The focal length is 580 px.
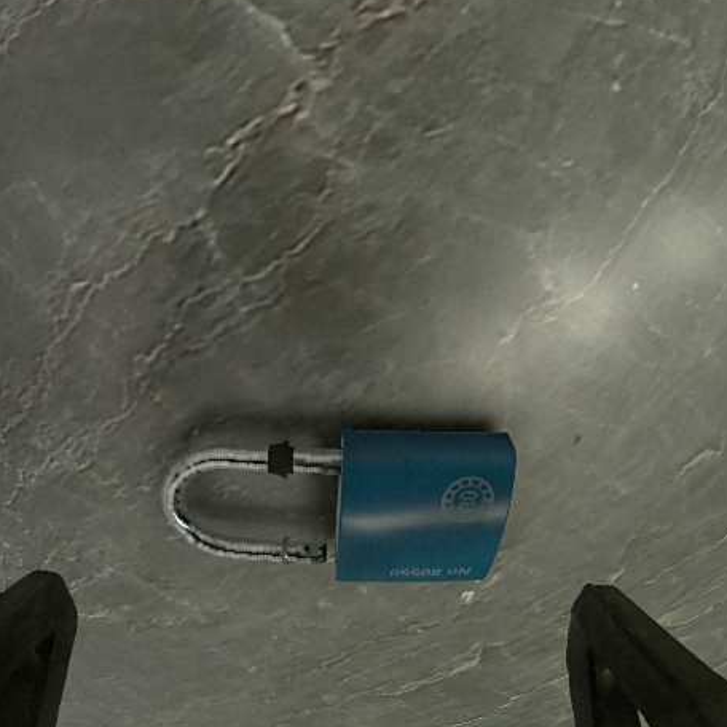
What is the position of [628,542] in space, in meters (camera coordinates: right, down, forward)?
(0.073, 0.051, 0.144)

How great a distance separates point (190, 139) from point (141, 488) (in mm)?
81

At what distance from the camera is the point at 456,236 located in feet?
0.33

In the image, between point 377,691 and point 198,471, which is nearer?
point 198,471

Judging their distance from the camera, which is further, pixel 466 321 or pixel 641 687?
pixel 466 321

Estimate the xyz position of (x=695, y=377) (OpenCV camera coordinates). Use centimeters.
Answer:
(7.7, 0.5, 11.9)

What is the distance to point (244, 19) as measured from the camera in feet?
0.27

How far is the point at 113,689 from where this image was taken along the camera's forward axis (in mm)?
176

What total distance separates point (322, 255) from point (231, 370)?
0.03 meters

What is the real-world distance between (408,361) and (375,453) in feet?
0.06

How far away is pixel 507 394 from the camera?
11.8cm

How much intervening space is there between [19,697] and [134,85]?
109 mm

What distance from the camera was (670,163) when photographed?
9.6cm

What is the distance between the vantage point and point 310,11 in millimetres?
81

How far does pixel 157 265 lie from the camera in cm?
10.1

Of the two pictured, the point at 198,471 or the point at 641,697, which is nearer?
the point at 641,697

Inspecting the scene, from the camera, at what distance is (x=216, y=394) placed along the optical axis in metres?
0.12

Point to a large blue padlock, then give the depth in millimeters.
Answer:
(413, 504), 111 millimeters
